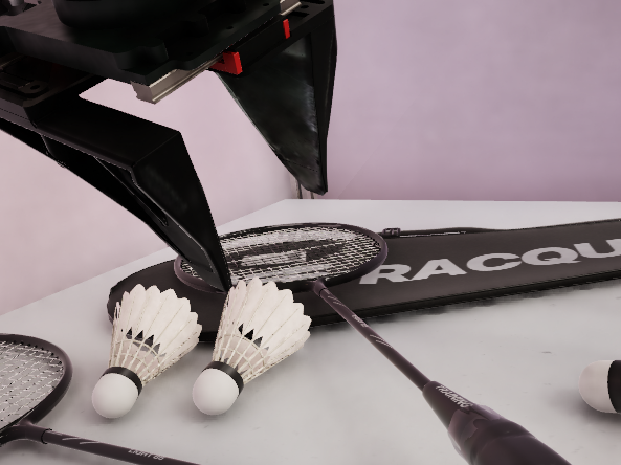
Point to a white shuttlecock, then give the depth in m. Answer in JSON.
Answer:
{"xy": [289, 322], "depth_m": 0.407}

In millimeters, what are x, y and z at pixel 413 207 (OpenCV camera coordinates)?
(133, -32, 807)

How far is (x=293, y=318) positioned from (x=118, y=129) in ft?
0.747

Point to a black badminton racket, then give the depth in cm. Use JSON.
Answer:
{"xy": [485, 432], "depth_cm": 23.7}

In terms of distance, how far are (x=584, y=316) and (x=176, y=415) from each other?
282 millimetres

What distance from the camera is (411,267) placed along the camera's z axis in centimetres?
56.0

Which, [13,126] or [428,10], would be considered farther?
[428,10]

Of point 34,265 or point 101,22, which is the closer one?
point 101,22

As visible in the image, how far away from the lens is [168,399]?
401mm

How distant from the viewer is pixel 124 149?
0.197m

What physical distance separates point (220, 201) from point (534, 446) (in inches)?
27.39

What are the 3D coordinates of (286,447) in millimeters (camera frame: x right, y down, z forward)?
(-13, 114, 332)

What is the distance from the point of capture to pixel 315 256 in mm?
612

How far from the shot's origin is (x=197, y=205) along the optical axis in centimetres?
22.0

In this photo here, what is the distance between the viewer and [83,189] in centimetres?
69.3

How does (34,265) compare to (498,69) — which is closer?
(34,265)

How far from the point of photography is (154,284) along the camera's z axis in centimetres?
57.9

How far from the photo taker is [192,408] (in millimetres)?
385

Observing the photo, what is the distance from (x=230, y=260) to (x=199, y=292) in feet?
0.276
